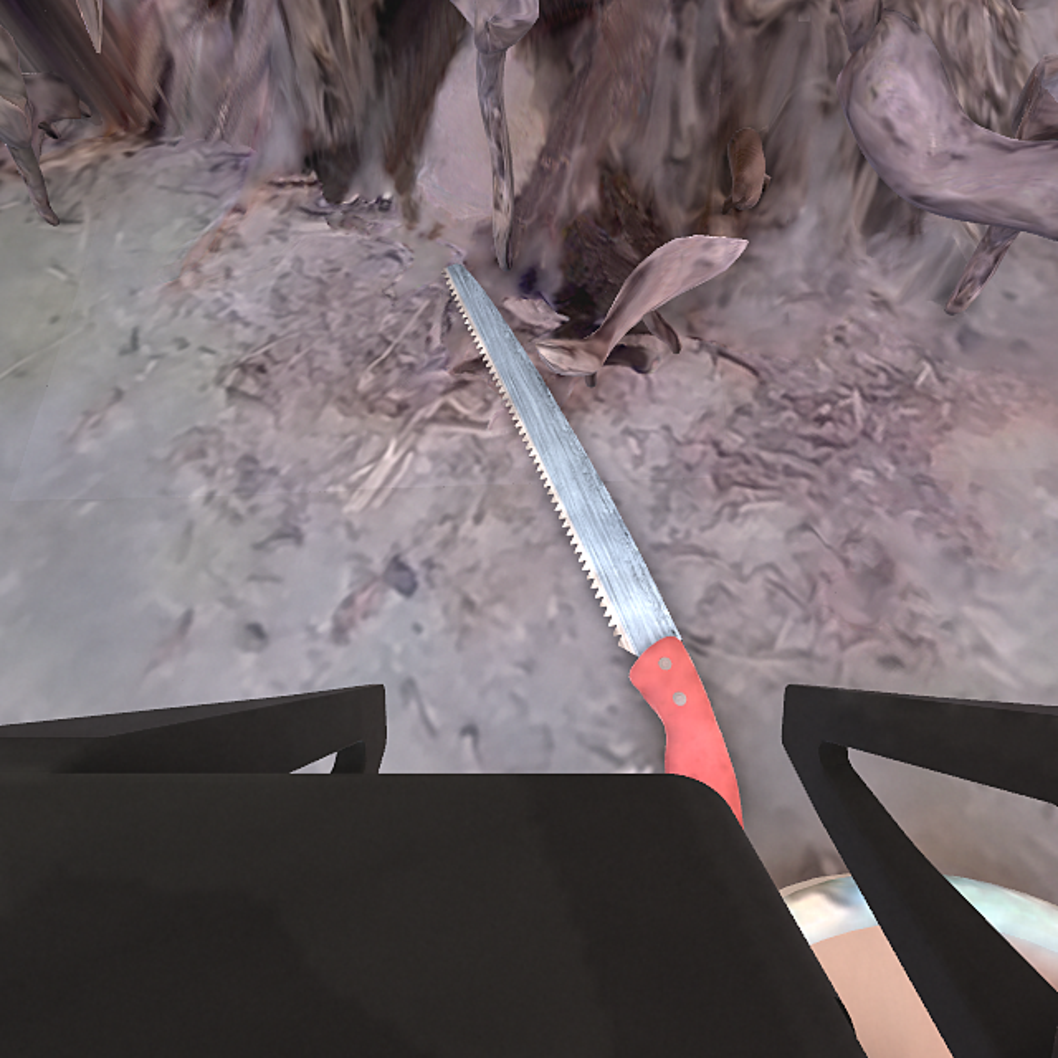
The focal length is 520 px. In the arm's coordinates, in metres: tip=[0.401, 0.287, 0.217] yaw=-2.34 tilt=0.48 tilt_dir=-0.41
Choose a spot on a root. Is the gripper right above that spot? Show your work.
Root: pixel (903, 86)
Where the gripper would land: (612, 699)
Gap right in the picture ~ 0.177 m
Gap up in the picture ~ 0.323 m
Picture right, in the arm's axes = (cos(yaw), sin(yaw)) = (cos(-2.34), sin(-2.34)) = (-0.696, -0.718)
Picture up, in the arm's axes = (-sin(yaw), cos(yaw)) = (0.718, -0.696)
Move = gap right * picture right + gap up * picture up = 0.177 * (-0.696, -0.718) + 0.323 * (0.718, -0.696) = (0.109, -0.352) m
Target = tip + move = (0.401, 0.287) + (0.109, -0.352) = (0.510, -0.065) m
Distance to move = sqrt(0.109**2 + (-0.352)**2) = 0.368 m
Lined up (within 0.02 m)? 0.368 >= 0.02, so no
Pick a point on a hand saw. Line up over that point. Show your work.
Hand saw: pixel (642, 599)
Where the gripper would land: (612, 699)
Gap right in the picture ~ 0.022 m
Gap up in the picture ~ 0.060 m
Picture right, in the arm's axes = (cos(yaw), sin(yaw)) = (cos(-2.34), sin(-2.34)) = (-0.696, -0.718)
Picture up, in the arm's axes = (-sin(yaw), cos(yaw)) = (0.718, -0.696)
Move = gap right * picture right + gap up * picture up = 0.022 * (-0.696, -0.718) + 0.060 * (0.718, -0.696) = (0.028, -0.058) m
Target = tip + move = (0.401, 0.287) + (0.028, -0.058) = (0.429, 0.229) m
Distance to move = sqrt(0.028**2 + (-0.058)**2) = 0.064 m
Lined up to begin with (within 0.02 m)? 0.064 >= 0.02, so no
